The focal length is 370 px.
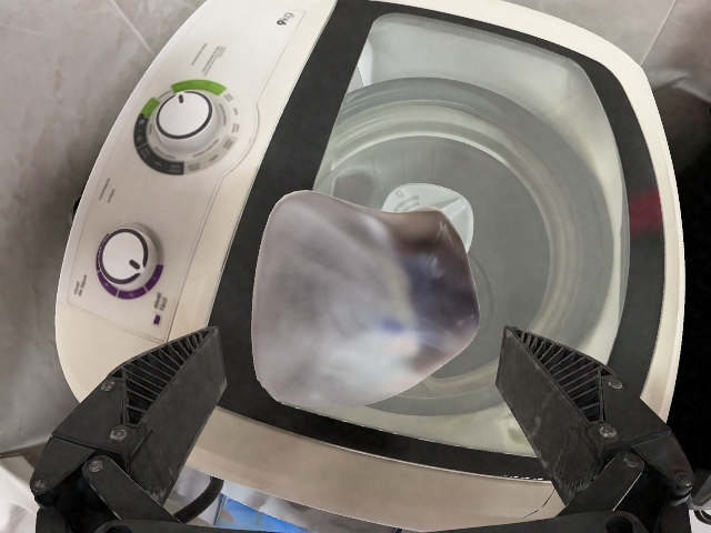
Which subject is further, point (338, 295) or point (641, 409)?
point (338, 295)

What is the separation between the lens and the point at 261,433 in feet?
0.817

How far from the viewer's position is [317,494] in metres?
0.241

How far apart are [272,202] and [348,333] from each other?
0.165 metres

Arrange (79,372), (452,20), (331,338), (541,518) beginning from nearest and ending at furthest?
(331,338) → (541,518) → (79,372) → (452,20)

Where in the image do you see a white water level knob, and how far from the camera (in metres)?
(128, 258), 0.264 metres

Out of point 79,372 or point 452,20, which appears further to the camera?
point 452,20

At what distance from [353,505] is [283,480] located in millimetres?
57

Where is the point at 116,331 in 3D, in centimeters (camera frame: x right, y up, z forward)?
(-20.5, -5.6, 26.7)

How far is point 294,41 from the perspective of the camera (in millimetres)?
354

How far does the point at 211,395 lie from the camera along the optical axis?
11.8cm

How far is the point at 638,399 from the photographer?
0.253 feet

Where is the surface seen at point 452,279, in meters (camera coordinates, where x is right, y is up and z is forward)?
(0.049, -0.006, 0.182)

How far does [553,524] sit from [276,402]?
0.245 m

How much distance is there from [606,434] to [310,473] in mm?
227

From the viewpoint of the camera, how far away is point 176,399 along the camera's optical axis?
92 mm

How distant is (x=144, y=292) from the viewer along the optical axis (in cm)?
27.8

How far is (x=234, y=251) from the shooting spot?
292 millimetres
